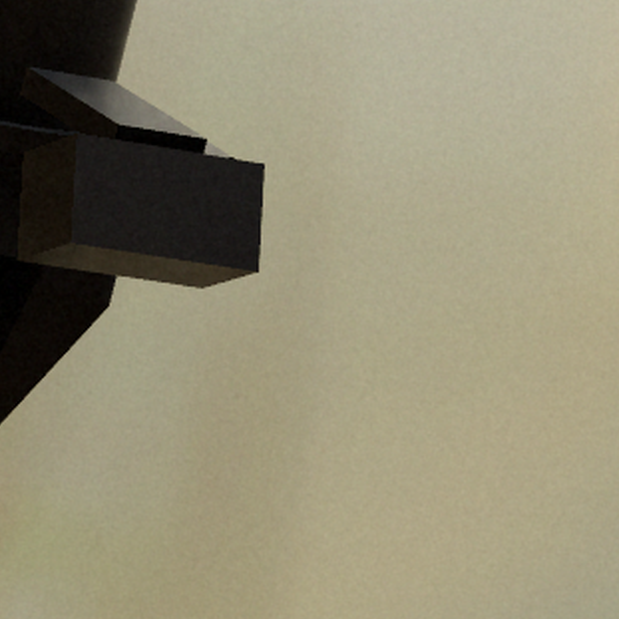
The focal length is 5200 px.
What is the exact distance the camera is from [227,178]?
3.395ft

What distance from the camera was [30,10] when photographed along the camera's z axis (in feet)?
3.552

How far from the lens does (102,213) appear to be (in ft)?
3.346

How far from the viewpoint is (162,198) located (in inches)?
40.43

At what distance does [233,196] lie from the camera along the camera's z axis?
3.395 ft

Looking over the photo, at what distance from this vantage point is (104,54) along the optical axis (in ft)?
3.601
